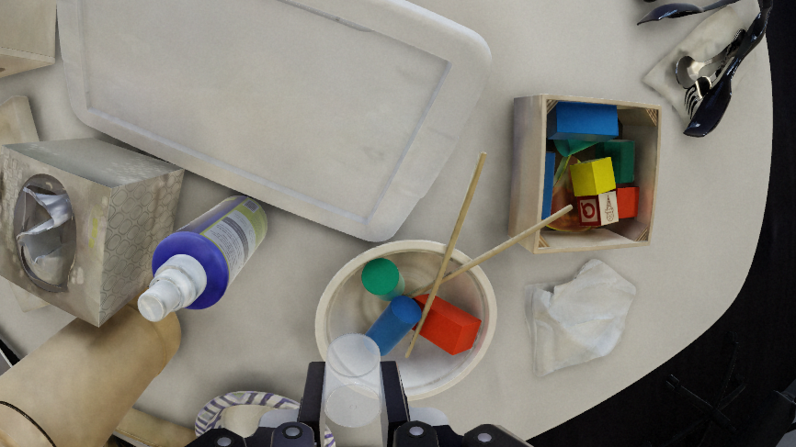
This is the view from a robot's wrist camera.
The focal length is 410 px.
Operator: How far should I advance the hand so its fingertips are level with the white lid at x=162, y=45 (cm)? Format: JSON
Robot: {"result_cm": 15.2}
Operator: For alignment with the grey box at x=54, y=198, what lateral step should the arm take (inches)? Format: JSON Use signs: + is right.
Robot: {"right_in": -8.1}
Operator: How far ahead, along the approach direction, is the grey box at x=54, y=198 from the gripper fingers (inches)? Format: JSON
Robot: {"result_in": 3.9}
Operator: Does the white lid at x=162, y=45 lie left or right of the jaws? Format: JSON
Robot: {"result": "left"}
